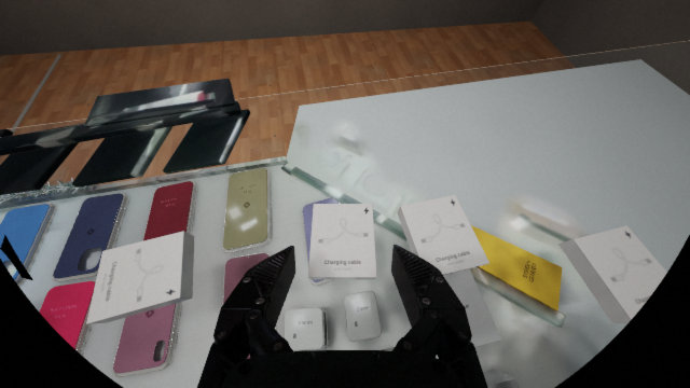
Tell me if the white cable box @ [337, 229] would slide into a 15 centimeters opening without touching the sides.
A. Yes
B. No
A

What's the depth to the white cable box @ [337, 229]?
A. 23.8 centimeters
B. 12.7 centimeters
A

